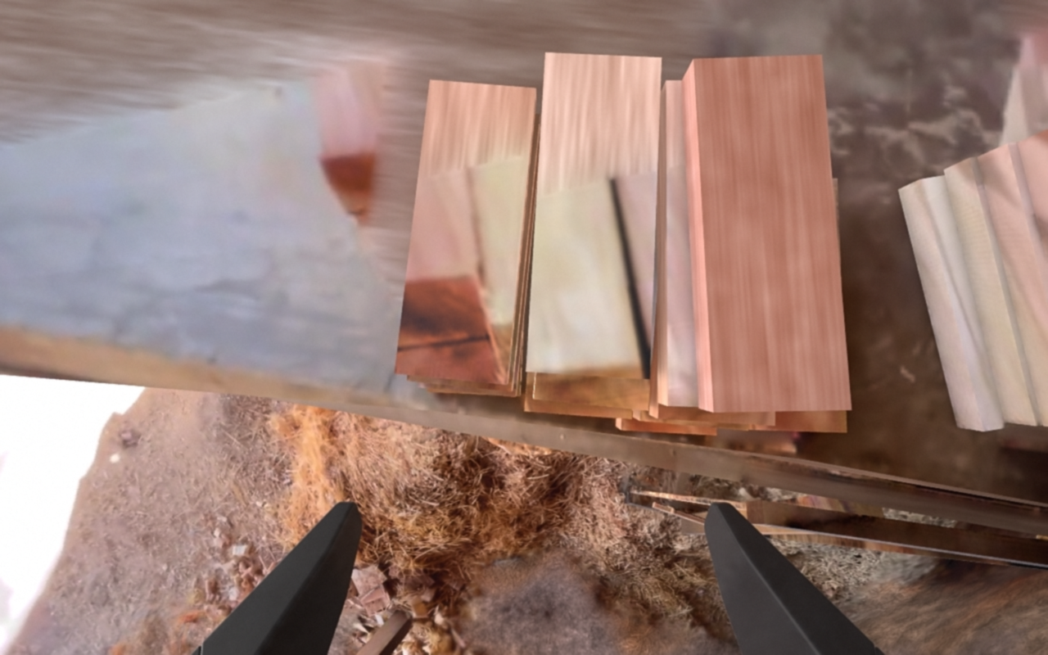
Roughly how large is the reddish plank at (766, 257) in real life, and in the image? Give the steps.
Physical span ~ 19.8 cm
Endpoints: (756, 56), (775, 411)
Span in pixels = sqrt((775 - 756)**2 + (411 - 56)**2) = 356 px
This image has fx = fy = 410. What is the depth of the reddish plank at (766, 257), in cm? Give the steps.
Distance = focal length * physical span / span in pixels = 410 * 19.8 / 356 = 22.8 cm
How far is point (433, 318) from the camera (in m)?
0.264
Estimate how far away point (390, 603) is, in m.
0.941
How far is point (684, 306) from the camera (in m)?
0.242
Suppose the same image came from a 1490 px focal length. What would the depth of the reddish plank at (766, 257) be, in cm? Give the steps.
Distance = focal length * physical span / span in pixels = 1490 * 19.8 / 356 = 82.9 cm
